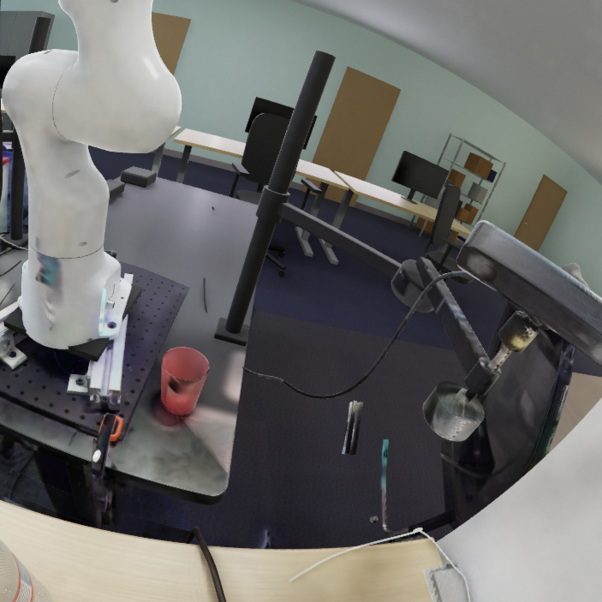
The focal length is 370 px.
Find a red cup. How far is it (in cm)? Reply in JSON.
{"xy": [190, 371], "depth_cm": 53.7}
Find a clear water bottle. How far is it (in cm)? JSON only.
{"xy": [6, 588], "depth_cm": 11.9}
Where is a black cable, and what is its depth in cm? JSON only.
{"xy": [214, 575], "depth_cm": 28.1}
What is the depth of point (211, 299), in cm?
79.7
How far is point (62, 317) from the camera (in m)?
0.438
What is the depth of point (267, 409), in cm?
162.1
